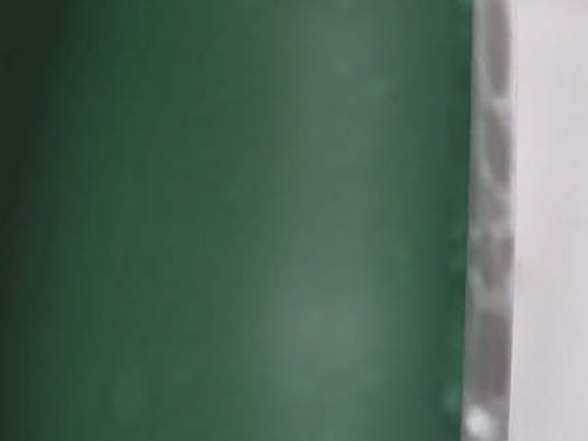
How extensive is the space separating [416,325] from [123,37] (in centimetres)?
13.9

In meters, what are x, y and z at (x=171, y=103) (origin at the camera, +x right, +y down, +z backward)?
(-0.041, -0.039, -0.216)

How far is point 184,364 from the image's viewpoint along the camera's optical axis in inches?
7.90

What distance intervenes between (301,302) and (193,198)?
4.8 cm

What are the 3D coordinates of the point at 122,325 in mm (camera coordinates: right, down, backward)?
(-55, 32, -207)

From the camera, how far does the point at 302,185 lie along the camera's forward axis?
0.665ft

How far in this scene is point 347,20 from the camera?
0.209 m

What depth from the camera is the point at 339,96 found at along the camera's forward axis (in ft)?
0.673

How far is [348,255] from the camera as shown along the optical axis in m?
0.196

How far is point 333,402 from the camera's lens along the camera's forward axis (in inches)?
7.48

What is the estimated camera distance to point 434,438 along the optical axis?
0.183m

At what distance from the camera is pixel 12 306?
0.707 feet

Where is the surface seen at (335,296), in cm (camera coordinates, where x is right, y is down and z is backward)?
(1.2, 2.2, -19.5)

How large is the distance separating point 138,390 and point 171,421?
0.58 inches

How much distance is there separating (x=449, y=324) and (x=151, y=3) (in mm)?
148

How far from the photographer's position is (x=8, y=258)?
0.718 ft

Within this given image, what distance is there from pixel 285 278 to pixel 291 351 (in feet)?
0.071
